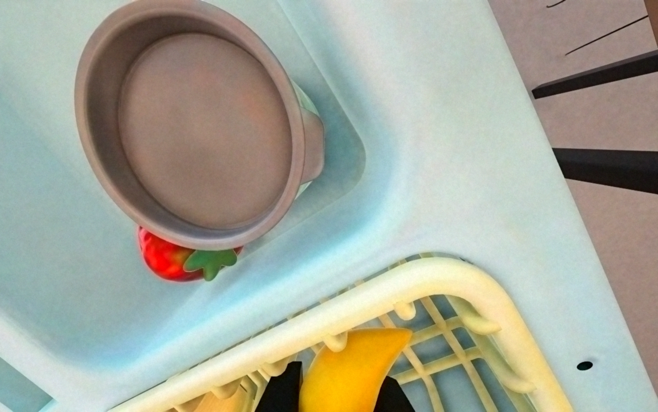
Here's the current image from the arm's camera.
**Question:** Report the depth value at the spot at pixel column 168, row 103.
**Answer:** 64 millimetres

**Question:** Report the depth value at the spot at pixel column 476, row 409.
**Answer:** 114 millimetres

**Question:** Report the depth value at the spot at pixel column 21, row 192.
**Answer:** 106 millimetres

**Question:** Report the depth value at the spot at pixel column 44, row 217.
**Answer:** 109 millimetres

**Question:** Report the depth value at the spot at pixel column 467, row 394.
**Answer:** 121 millimetres

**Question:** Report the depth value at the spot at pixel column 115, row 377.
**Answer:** 92 millimetres

